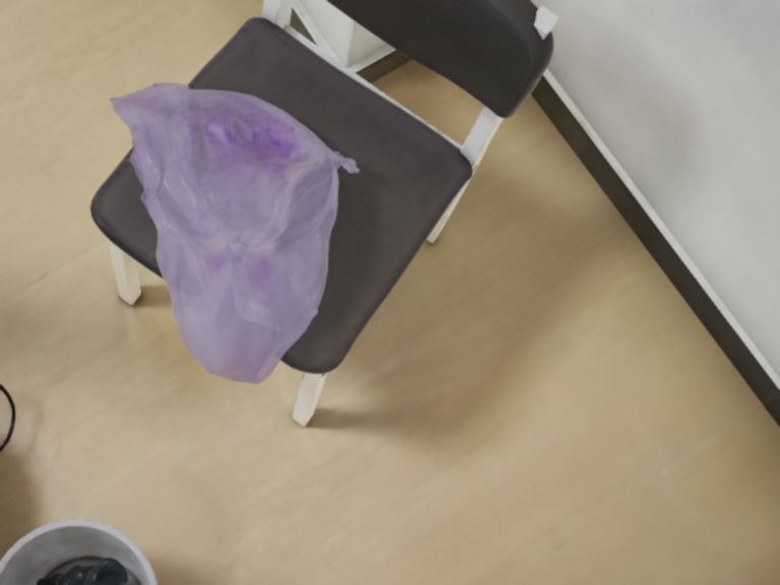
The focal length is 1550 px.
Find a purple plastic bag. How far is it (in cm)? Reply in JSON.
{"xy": [254, 221], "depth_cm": 196.1}
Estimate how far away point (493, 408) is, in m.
2.465
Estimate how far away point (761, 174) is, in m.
2.110
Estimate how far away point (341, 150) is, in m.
2.084
